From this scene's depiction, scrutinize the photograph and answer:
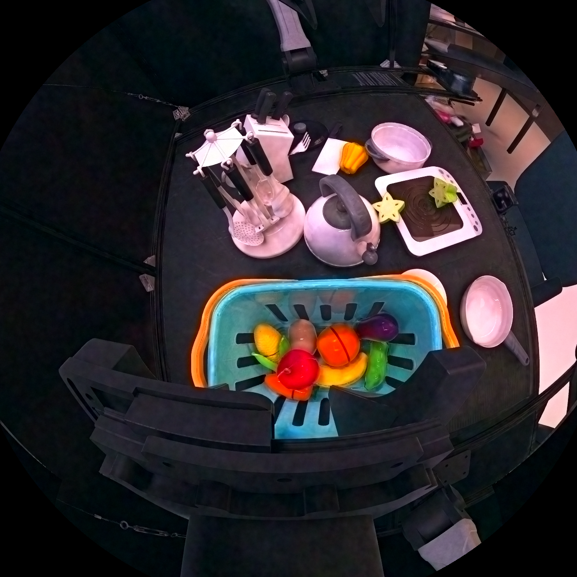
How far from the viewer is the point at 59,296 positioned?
18.6 centimetres

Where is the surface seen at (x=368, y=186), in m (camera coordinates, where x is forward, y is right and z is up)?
(0.358, 0.147, 0.188)

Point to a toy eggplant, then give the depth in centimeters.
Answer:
(386, 324), 23.9 centimeters

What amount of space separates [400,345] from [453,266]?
7.15 inches

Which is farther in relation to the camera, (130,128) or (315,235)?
(130,128)

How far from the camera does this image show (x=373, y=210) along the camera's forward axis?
0.290 m

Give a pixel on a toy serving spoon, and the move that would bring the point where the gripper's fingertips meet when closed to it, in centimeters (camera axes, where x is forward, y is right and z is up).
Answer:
(278,200), offset (15.9, -0.8, 20.5)

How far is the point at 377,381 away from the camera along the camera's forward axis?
263mm

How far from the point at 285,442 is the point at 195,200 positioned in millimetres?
500

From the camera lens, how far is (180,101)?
494 millimetres

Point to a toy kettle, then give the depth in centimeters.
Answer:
(361, 244), 28.1 centimeters

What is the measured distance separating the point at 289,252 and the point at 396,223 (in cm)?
17.9

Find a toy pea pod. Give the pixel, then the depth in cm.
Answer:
(379,361), 26.7 cm

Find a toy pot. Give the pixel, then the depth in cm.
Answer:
(401, 155), 35.5 cm

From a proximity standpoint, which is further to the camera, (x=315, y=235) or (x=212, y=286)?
(x=212, y=286)

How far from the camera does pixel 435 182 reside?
272mm

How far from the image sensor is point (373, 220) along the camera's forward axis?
0.930ft

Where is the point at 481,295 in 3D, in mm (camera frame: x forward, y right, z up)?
(275, 331, -13)

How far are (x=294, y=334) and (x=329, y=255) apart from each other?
12.1cm

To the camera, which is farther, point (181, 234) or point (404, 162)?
point (181, 234)

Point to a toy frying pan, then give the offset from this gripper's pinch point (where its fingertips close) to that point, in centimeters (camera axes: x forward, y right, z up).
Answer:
(487, 311), offset (11.7, 34.9, 3.5)

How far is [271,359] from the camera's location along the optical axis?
284 millimetres

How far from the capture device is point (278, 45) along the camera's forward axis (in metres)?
0.394
